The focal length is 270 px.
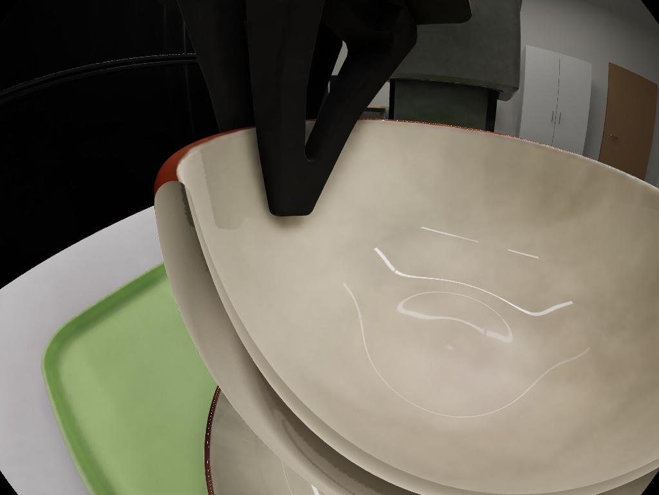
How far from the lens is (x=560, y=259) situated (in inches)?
2.83

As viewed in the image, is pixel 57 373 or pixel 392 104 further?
pixel 392 104

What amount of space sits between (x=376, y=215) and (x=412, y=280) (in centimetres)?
2.7

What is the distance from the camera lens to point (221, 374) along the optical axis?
0.023 m

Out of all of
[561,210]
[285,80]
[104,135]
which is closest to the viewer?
[285,80]

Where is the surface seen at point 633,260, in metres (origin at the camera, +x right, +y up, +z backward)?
(0.086, -0.004, -0.043)

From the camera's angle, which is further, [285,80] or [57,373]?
[57,373]

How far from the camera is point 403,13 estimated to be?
61mm

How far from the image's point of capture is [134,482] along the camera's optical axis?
0.063 metres

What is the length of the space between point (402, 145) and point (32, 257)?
4.166 feet

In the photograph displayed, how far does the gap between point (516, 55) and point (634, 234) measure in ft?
0.754

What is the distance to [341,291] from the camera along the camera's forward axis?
0.082 m

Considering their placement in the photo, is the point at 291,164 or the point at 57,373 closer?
the point at 291,164

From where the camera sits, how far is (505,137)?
84 mm

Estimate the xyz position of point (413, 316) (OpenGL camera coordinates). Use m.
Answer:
(0.025, -0.021, -0.079)

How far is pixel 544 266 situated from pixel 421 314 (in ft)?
0.164

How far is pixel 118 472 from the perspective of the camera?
0.064m

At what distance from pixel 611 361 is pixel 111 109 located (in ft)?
4.797

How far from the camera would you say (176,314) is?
0.158m

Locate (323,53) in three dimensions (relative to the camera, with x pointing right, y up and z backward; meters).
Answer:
(-0.002, 0.069, -0.080)

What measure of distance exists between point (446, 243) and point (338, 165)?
0.051 meters

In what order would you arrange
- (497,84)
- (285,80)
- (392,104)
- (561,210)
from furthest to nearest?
(392,104)
(497,84)
(561,210)
(285,80)

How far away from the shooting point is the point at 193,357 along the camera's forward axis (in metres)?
0.130
